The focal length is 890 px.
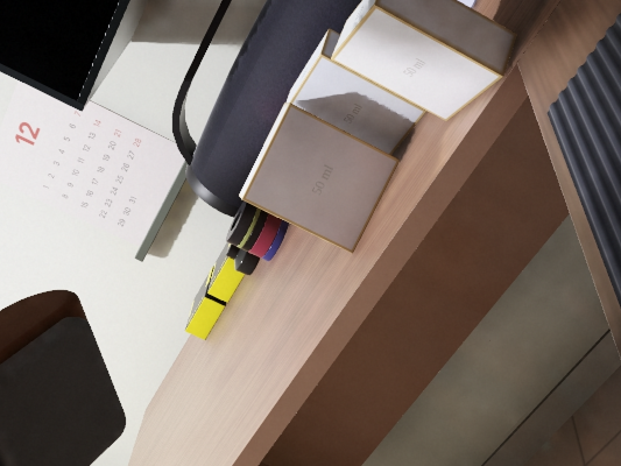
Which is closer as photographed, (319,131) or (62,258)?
(319,131)

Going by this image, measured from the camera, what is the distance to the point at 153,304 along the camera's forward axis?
5.749 feet

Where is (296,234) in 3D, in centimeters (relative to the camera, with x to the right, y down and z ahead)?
(-1.9, 0.2, 124.3)

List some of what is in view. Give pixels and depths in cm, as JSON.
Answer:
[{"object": "white box", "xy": [471, 46], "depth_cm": 72.9}, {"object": "tape roll", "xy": [270, 230], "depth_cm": 131.1}]

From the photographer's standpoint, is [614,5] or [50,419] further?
[614,5]

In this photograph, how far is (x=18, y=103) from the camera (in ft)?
5.041

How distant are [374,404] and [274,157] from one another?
1.011 meters

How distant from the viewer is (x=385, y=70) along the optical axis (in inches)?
30.87

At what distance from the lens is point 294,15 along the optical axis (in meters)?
1.215

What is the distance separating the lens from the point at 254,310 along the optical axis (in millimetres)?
1276

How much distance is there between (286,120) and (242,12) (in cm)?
59.6

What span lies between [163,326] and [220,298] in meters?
0.308

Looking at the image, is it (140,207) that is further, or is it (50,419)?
(140,207)

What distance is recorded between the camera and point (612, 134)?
0.506 metres

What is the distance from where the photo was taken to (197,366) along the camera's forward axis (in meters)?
1.522

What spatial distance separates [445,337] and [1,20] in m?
0.955

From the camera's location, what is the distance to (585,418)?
5.815 feet

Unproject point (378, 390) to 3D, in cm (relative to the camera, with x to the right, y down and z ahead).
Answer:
(13.5, 31.5, 177.6)
